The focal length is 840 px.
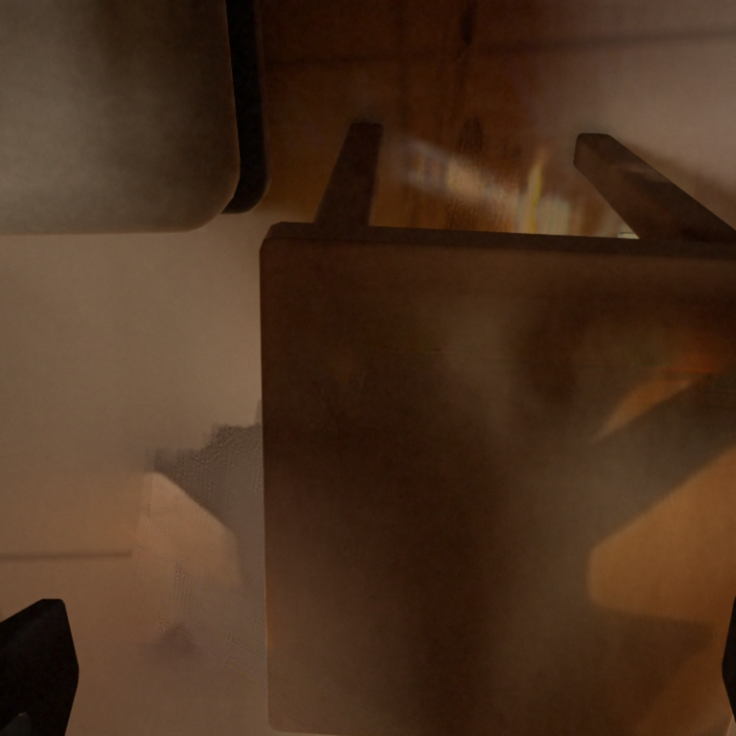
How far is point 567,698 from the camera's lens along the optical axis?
0.401 meters

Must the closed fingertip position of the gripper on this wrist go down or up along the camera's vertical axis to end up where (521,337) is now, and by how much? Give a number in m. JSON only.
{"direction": "up", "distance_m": 0.048}

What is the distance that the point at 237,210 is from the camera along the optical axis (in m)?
0.574

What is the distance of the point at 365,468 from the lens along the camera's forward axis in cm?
35.2

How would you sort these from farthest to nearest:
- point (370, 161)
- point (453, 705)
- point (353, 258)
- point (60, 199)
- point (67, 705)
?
point (370, 161) > point (60, 199) > point (453, 705) > point (353, 258) > point (67, 705)

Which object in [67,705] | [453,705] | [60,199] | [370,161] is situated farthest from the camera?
[370,161]

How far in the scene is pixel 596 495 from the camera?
353 mm

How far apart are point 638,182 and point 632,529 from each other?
22.3 cm

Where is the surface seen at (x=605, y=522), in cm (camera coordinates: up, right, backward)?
(-6.6, 10.2, -35.9)

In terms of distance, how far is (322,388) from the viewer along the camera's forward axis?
0.338 m

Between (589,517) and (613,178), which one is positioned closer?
(589,517)

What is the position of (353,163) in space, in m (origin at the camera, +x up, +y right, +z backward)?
(0.123, -0.009, -0.505)

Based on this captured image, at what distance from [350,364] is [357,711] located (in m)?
0.187

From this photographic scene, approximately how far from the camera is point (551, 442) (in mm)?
343

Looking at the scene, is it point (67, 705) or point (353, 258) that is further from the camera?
point (353, 258)

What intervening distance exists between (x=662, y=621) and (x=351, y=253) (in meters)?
0.221

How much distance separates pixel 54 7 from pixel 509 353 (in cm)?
30.6

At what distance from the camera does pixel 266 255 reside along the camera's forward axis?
0.315 meters

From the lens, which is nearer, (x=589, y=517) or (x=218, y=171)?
(x=589, y=517)

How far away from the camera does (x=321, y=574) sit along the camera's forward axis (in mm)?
377

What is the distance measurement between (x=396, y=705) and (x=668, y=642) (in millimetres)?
132

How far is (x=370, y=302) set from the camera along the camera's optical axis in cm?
32.1

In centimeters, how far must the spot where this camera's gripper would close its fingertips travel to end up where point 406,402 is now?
22.6

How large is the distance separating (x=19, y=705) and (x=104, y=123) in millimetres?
416

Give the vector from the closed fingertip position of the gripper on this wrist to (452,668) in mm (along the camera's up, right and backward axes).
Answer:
(-106, 36, -283)

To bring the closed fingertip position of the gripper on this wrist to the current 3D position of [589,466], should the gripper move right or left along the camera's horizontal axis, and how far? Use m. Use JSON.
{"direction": "right", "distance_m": 0.088}

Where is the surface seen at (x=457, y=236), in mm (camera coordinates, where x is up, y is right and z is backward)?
(51, 35, -325)
